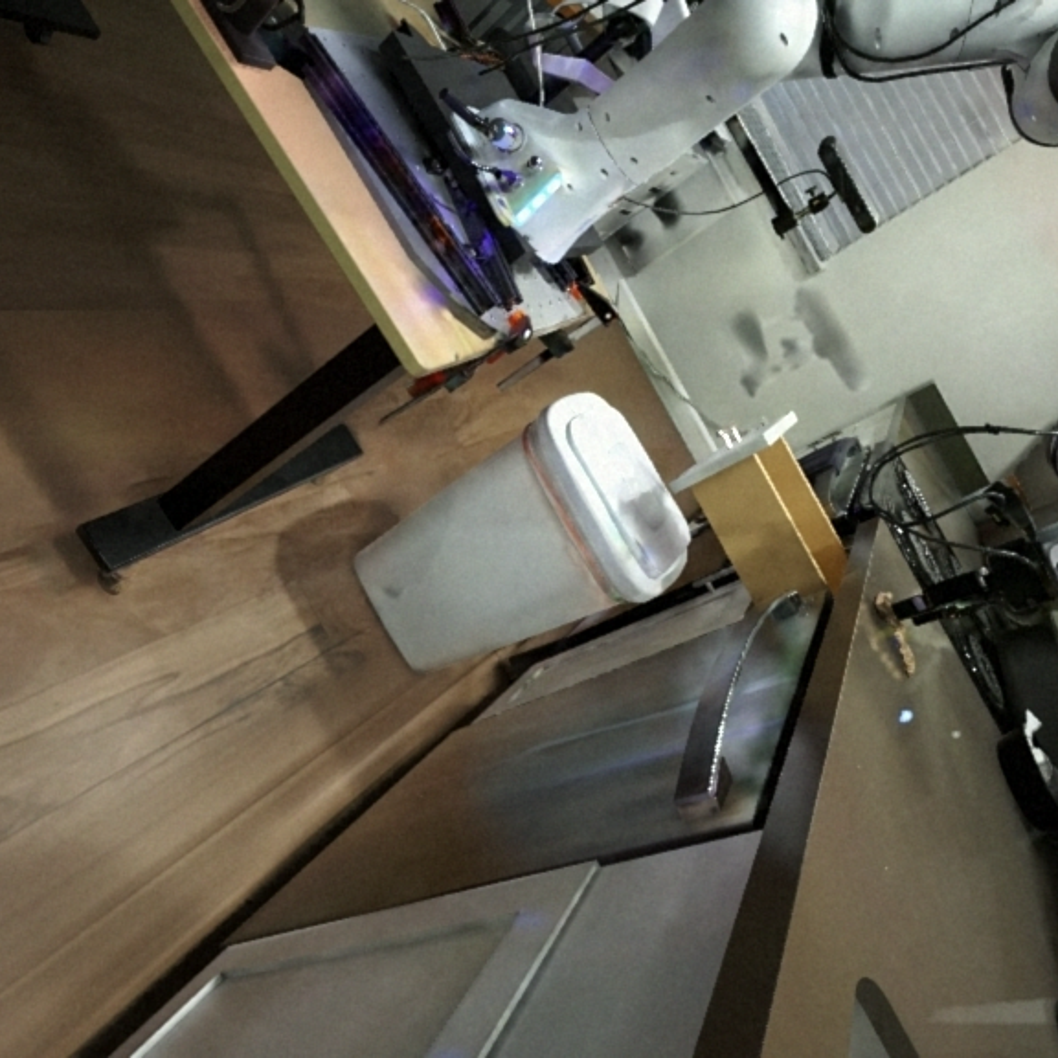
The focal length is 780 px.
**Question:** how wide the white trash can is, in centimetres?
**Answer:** 33.4 centimeters.

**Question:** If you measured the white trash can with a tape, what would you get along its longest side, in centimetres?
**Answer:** 63.6 centimeters.

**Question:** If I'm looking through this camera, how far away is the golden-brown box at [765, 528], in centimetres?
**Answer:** 119.8 centimeters.

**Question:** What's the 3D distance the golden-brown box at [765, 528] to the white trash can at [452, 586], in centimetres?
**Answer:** 60.2 centimeters.

